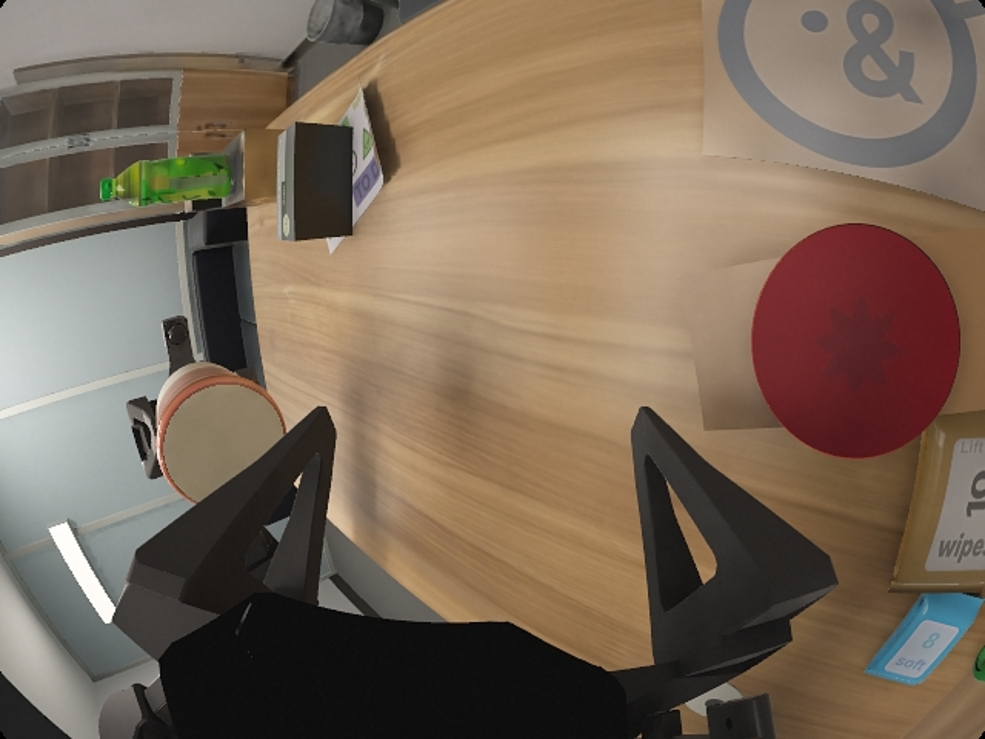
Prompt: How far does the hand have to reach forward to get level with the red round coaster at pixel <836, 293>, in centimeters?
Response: About 2.0 cm

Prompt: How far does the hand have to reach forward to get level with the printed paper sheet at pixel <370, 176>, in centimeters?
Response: About 36.2 cm

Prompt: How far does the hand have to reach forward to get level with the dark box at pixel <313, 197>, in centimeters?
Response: About 34.4 cm

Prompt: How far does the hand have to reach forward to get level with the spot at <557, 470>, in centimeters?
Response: About 10.5 cm

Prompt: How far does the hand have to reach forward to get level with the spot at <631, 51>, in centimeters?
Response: About 20.7 cm

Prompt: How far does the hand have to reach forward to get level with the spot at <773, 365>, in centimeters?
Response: About 1.9 cm

